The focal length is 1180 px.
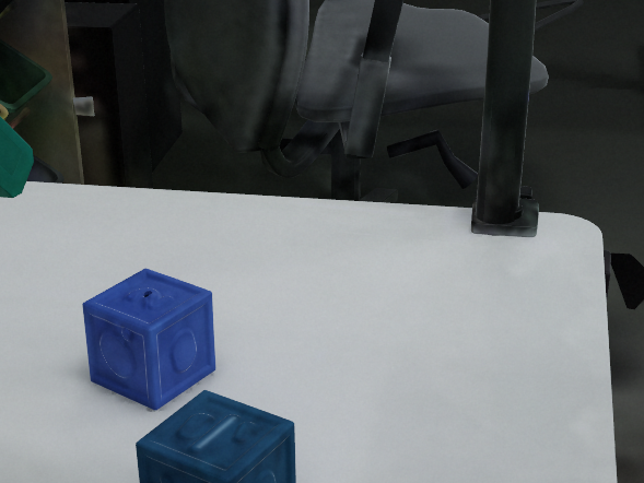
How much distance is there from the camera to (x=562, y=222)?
0.88m

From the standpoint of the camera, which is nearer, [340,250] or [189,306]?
[189,306]

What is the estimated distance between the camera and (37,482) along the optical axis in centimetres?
59.9

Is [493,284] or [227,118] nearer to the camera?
[493,284]

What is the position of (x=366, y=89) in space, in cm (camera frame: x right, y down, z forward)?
(7.1, -24.6, 193.7)

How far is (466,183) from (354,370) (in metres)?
1.50

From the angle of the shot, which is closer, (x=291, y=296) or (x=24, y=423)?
(x=24, y=423)

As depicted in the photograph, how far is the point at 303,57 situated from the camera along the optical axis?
76.81 inches

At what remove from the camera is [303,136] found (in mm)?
2115

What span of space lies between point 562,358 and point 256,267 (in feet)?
0.73

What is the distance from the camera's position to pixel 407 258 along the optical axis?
829mm

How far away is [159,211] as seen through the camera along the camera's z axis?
904 millimetres

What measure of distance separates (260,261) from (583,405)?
25.9 cm

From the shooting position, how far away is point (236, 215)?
35.26 inches

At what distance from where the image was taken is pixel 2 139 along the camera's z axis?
1.394 feet

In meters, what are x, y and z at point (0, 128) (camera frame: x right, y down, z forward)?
(-0.116, -0.041, 0.423)

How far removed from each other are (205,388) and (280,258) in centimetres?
17.2
